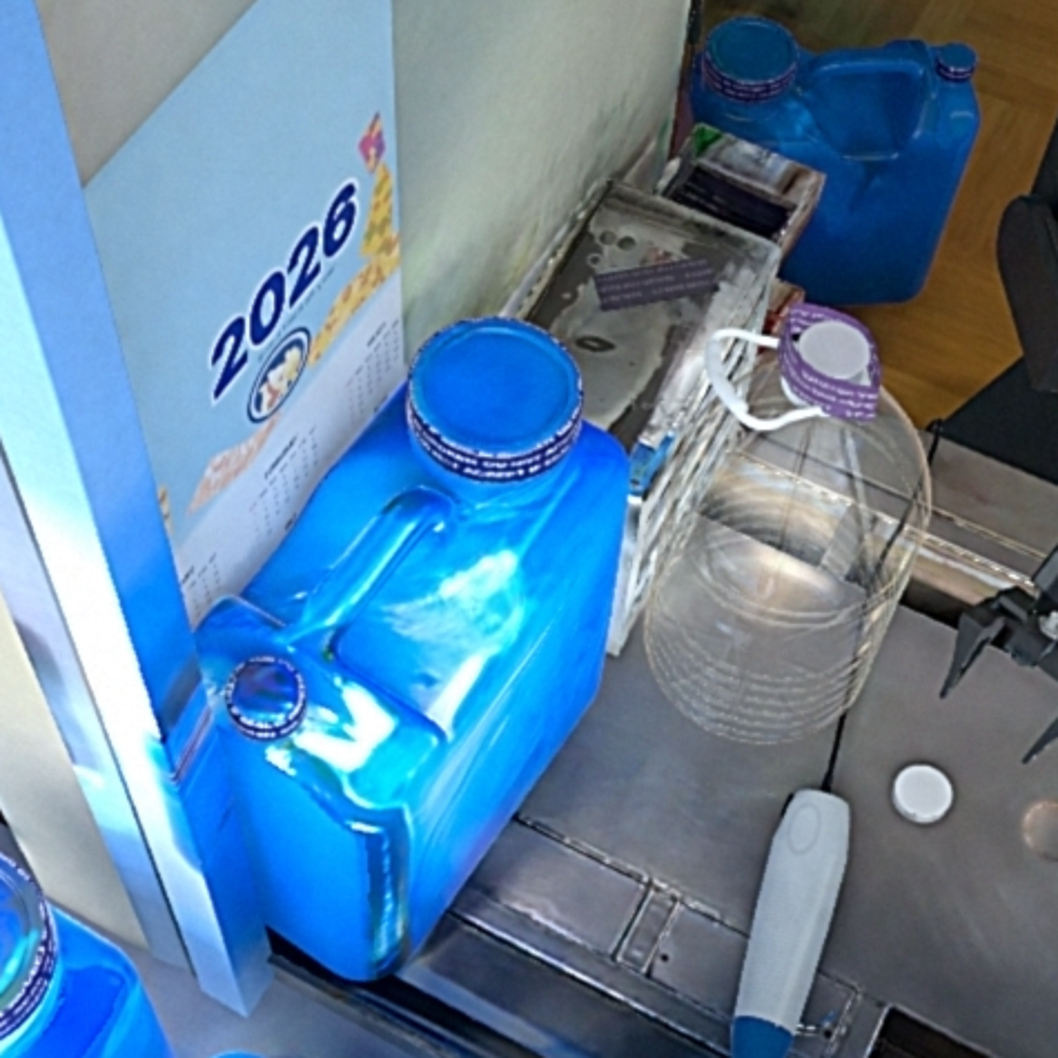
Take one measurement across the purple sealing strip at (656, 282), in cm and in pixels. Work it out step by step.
Actual span ≈ 9.6 cm
Edge pixels: (597, 293), (714, 273)
Span in the image = sqrt((714 - 597)^2 + (293 - 273)^2) = 119 px
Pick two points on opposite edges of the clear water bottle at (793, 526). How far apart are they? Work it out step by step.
Actual span ≈ 18.0 cm
Edge pixels: (668, 494), (915, 558)
Span in the image = sqrt((915 - 668)^2 + (558 - 494)^2) = 255 px
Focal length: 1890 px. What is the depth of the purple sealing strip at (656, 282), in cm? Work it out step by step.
Distance = focal length * actual span / span in the image = 1890 * 9.6 / 119 = 152.5 cm
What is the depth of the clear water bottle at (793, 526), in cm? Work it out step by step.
Distance = focal length * actual span / span in the image = 1890 * 18.0 / 255 = 133.4 cm
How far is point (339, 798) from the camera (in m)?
1.151
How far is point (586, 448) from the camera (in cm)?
127.1
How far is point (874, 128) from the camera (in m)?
2.373
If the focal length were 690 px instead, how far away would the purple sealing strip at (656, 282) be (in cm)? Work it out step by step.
Distance = focal length * actual span / span in the image = 690 * 9.6 / 119 = 55.7 cm
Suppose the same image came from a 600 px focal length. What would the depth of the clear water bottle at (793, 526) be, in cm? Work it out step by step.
Distance = focal length * actual span / span in the image = 600 * 18.0 / 255 = 42.4 cm
